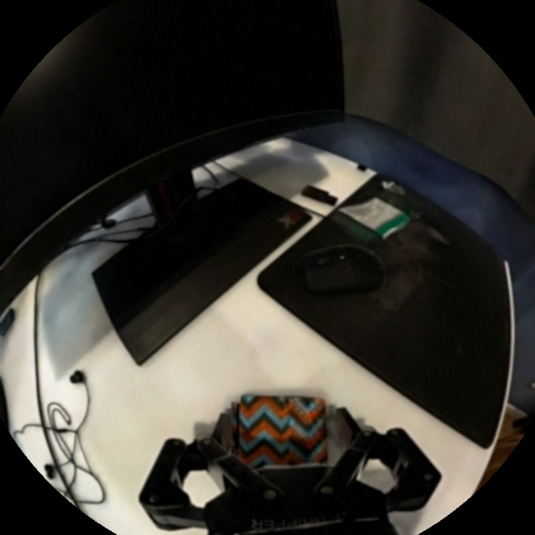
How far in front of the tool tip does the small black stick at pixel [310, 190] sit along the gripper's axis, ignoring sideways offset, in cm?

16.4 cm

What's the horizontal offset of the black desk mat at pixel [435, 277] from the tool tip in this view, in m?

Right 0.236 m

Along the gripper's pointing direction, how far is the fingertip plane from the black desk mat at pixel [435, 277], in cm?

8.3 cm

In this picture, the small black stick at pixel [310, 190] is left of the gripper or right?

Right

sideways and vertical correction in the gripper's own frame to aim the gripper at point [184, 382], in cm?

Left 9.4 cm, up 1.8 cm

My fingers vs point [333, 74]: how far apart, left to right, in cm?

Right 8.5 cm

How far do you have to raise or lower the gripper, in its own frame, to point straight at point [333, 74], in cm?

Up 42.1 cm

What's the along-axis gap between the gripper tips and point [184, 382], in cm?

2.1 cm

